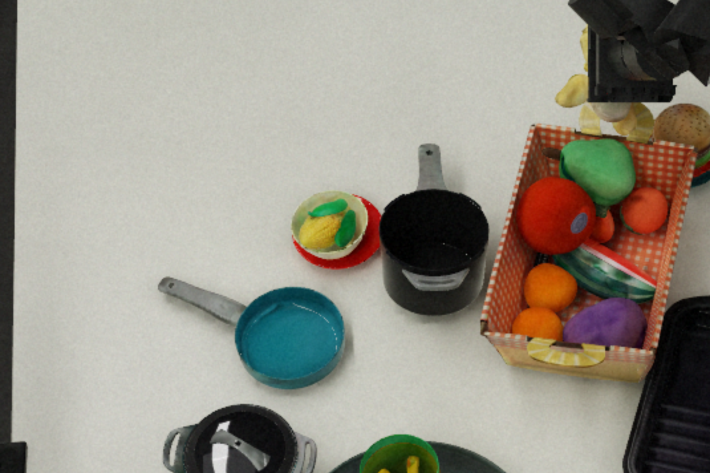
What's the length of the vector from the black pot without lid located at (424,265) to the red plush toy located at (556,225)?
About 17 cm.
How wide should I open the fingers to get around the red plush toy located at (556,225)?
About 8 cm.
